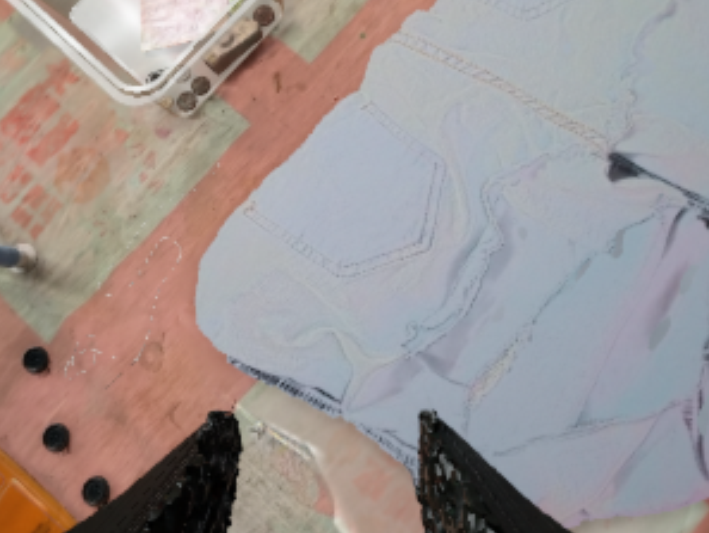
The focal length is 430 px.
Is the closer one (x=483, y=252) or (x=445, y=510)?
(x=445, y=510)

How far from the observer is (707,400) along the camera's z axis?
0.276 metres

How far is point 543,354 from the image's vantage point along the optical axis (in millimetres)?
283

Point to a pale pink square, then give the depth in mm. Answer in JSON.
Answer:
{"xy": [170, 3], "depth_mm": 340}

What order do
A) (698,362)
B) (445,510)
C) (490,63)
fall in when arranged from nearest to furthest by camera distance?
(445,510) < (698,362) < (490,63)

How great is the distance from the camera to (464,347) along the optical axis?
0.287 meters

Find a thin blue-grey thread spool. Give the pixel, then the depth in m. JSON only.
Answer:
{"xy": [8, 256], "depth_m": 0.299}

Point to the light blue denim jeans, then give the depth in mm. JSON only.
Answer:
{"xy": [681, 77], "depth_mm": 304}

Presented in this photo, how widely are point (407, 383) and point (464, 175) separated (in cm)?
14.8

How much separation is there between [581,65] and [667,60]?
0.184 ft

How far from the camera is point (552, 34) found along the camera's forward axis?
0.315 meters

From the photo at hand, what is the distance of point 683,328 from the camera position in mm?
283

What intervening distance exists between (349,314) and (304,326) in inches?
1.30

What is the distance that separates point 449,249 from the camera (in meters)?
0.296

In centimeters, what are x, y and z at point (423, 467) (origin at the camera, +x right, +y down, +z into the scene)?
(1.4, 4.2, 9.1)

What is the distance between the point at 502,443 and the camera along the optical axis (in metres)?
0.278

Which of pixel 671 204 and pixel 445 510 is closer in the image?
pixel 445 510

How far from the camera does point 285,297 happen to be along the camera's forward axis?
0.299m

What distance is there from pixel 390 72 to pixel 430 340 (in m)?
0.198

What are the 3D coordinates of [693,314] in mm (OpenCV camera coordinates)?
(214, 30, 284)
